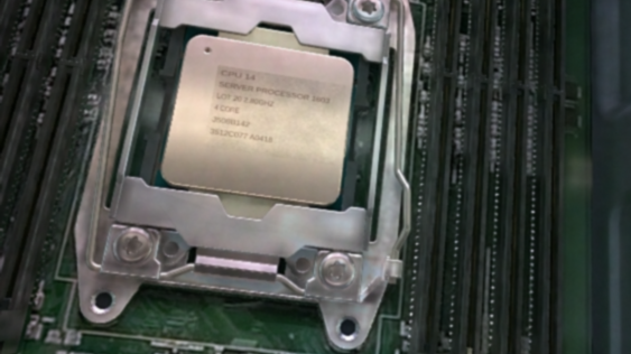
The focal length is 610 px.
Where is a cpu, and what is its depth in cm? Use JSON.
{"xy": [277, 123], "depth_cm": 15.0}
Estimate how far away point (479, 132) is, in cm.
16.5
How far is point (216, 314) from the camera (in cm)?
14.4
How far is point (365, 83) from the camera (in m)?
0.16
